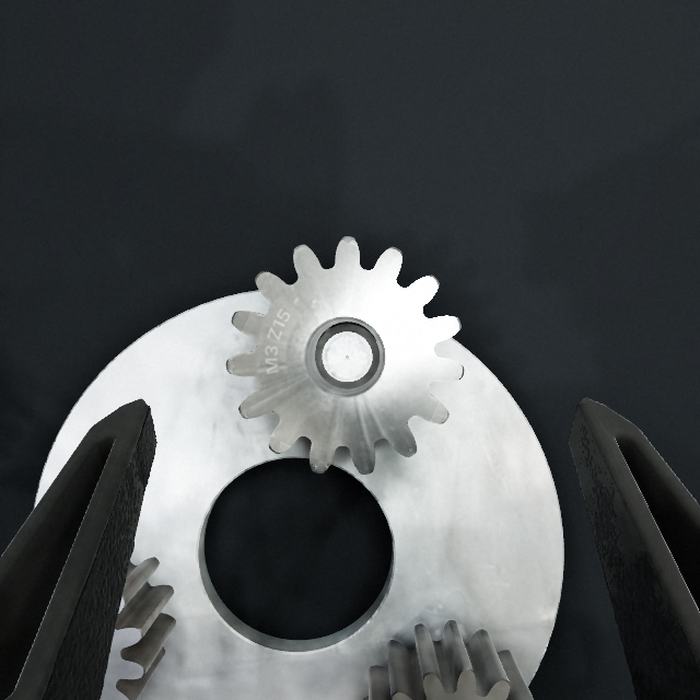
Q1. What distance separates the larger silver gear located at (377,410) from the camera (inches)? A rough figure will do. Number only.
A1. 6

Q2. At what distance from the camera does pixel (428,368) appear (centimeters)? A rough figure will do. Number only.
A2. 15

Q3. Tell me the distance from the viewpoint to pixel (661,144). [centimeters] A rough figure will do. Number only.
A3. 18

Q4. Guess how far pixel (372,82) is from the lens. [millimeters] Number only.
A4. 185

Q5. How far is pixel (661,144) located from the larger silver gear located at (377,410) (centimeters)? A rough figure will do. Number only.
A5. 11

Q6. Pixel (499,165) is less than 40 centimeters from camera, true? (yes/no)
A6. Yes.

